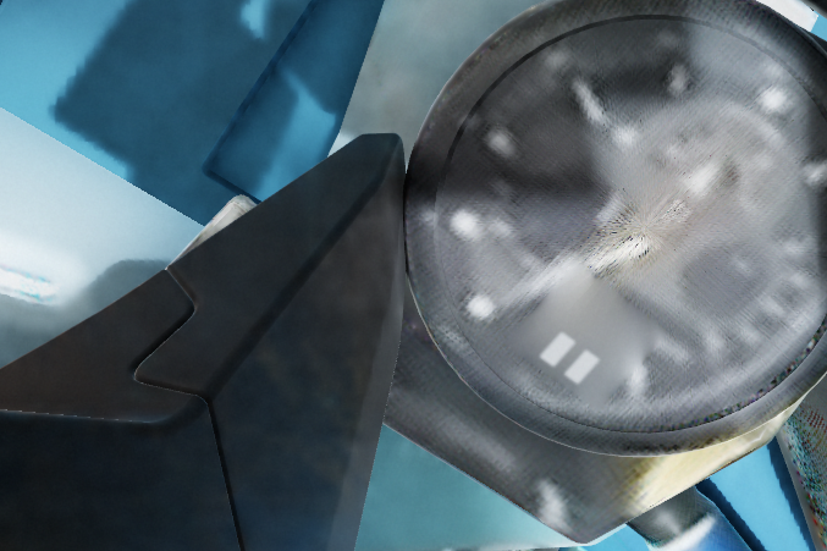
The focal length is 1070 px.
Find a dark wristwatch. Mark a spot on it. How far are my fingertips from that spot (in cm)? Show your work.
Where the fingertips would meet: pixel (633, 174), depth ≈ 11.1 cm
Dark wristwatch: pixel (712, 218), depth ≈ 10.4 cm
Forward = object depth − fingertip depth = 10.4 − 11.1 = -0.7 cm
Right of the fingertips ≈ 0.7 cm
Down from the fingertips ≈ 0.4 cm
Distance = √(forward² + right² + down²) = √((-0.7)² + 0.7² + 0.4²) = 1.1 cm
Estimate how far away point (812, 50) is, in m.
0.102
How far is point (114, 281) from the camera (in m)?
0.177
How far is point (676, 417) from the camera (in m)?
0.107
